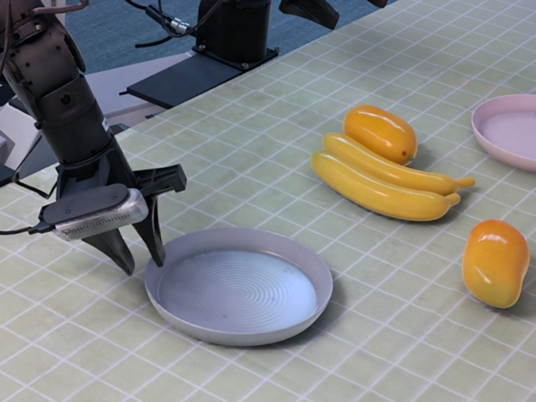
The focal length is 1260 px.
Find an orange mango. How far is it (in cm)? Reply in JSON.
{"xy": [491, 263], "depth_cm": 123.4}
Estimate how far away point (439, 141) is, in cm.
155.3
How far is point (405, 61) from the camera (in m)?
1.75
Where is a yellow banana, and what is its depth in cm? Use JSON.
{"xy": [334, 176], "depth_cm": 141.1}
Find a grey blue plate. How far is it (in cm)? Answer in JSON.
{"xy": [199, 275], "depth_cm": 126.7}
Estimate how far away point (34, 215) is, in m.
1.35
